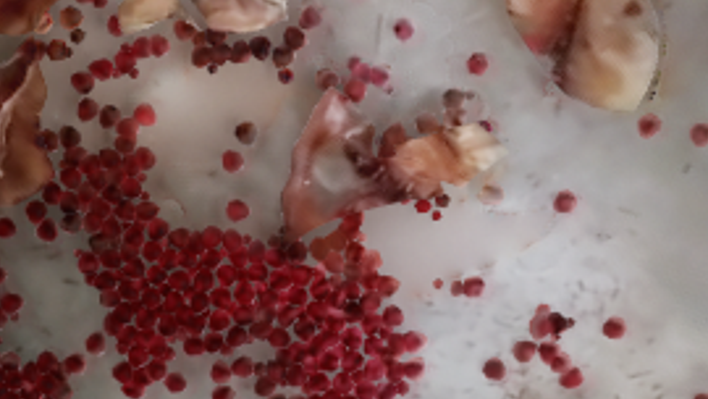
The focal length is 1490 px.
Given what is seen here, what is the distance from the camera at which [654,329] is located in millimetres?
309

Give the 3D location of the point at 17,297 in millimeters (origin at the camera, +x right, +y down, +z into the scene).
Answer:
(-70, 20, 305)

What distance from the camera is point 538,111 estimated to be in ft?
1.000

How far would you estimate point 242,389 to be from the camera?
310 mm

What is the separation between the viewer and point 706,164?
0.306 metres

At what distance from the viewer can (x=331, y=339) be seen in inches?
12.03

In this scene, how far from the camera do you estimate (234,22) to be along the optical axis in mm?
295

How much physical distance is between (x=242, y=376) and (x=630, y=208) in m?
0.086

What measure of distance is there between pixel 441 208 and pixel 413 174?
1.2cm

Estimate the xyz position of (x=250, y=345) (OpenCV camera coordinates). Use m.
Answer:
(-0.022, 0.030, 0.309)

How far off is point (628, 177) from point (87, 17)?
0.115 meters

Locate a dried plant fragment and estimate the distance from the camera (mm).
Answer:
(352,185), 299 mm

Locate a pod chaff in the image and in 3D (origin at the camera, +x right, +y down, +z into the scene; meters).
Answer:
(22,80), at (-0.067, -0.024, 0.297)

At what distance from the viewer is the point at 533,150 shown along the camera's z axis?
0.306 meters

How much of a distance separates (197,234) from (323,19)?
51 mm

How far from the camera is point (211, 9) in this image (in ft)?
0.967
